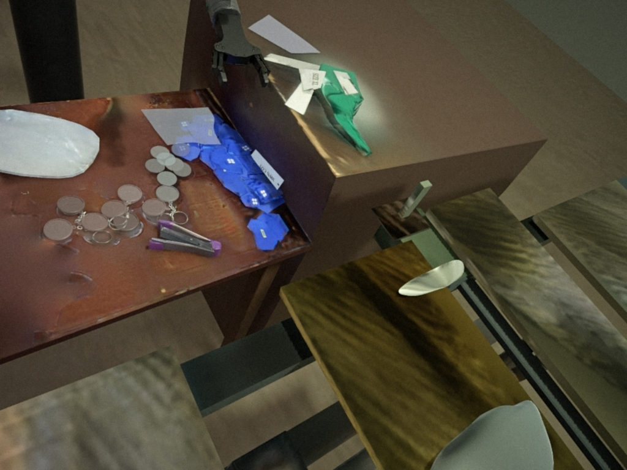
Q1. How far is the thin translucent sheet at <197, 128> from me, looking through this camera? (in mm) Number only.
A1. 946

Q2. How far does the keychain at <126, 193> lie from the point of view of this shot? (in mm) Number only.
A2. 795

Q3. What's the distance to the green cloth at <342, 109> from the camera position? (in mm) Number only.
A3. 809

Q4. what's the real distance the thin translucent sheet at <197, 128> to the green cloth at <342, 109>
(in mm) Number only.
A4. 337

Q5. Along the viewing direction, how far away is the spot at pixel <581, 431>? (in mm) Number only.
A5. 545

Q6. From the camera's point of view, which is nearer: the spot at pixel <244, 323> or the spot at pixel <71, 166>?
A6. spot at pixel <71, 166>

